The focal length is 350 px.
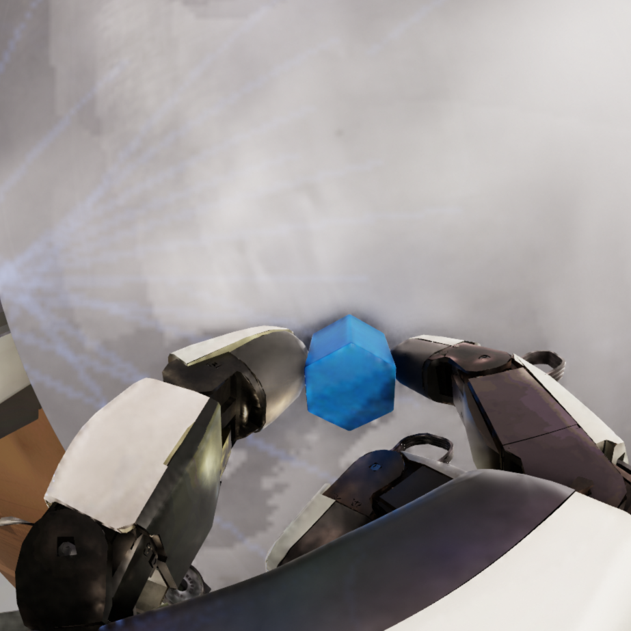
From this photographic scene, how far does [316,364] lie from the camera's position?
11.2 centimetres

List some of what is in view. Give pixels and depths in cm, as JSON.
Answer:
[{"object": "small blue block", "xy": [335, 389], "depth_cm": 11.4}]

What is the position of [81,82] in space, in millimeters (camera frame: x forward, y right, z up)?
(125, -123, 113)

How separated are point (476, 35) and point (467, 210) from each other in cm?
8.1

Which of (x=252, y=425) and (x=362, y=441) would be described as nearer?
(x=252, y=425)

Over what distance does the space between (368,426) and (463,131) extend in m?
0.137

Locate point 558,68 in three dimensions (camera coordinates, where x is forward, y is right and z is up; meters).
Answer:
(0.104, 0.109, 0.111)

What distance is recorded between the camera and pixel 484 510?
3.5 centimetres

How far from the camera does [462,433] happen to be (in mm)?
158

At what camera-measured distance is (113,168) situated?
13.6 cm

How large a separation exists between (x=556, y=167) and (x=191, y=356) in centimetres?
16.0

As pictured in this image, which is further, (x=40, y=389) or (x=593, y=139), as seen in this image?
(x=40, y=389)

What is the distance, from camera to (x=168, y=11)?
0.369ft

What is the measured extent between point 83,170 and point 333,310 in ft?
0.458

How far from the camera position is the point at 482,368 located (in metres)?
0.086

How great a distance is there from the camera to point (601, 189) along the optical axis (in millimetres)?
118

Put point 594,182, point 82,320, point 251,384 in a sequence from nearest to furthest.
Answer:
point 251,384
point 594,182
point 82,320

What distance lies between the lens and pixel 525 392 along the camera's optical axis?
6.9 centimetres
